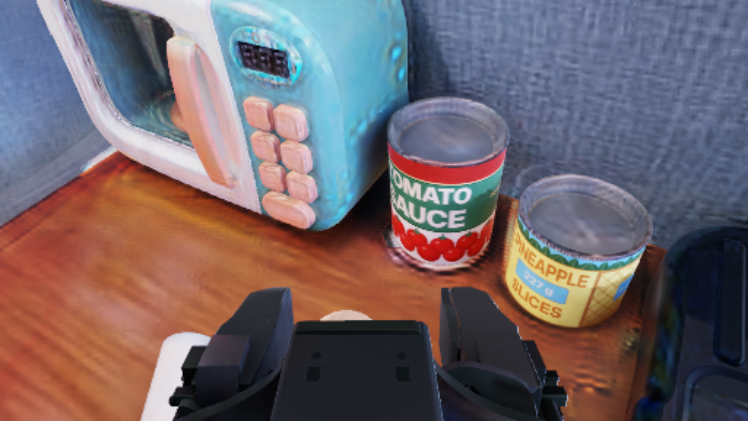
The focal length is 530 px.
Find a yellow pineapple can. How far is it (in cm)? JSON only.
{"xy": [589, 224], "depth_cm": 28.3}
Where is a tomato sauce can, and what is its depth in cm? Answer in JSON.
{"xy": [433, 190], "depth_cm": 28.8}
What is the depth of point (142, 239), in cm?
35.3
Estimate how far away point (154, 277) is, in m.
0.329
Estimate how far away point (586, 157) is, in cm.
32.5
